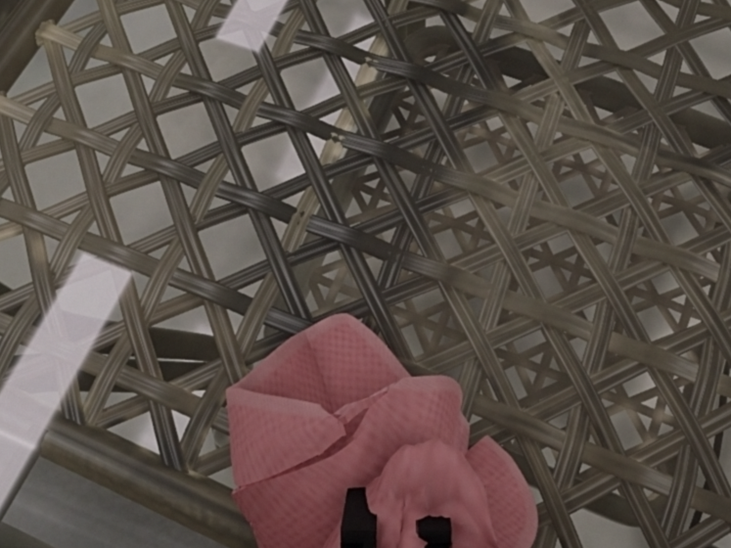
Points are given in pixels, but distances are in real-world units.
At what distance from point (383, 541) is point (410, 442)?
0.085 feet

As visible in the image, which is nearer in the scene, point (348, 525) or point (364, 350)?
point (348, 525)

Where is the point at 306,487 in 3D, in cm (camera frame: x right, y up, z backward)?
(-1.4, -5.2, -16.0)

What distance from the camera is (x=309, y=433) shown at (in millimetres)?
157

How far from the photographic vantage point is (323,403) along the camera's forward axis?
21.0cm

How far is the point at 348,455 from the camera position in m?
0.16

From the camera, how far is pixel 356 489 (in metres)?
0.16

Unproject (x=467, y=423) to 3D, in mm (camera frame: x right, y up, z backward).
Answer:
(33, -48, -208)

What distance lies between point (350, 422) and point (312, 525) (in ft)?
0.17

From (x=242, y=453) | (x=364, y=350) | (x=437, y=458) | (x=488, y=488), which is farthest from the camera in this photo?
(x=364, y=350)

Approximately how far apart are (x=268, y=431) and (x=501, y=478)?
7.9cm

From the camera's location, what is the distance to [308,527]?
16.2 centimetres

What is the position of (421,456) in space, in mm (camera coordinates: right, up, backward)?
(13, -41, -147)

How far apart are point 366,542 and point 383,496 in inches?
0.41

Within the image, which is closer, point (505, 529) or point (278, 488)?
point (278, 488)

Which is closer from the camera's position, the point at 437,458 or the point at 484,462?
the point at 437,458

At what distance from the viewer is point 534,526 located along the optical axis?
189mm

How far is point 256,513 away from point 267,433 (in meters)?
0.02

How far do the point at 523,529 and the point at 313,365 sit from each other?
83 millimetres

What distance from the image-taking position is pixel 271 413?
0.17 m

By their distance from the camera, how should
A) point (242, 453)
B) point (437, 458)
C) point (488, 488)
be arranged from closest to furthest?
point (437, 458)
point (242, 453)
point (488, 488)

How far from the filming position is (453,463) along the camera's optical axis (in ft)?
0.47

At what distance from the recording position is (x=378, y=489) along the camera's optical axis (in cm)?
15.2
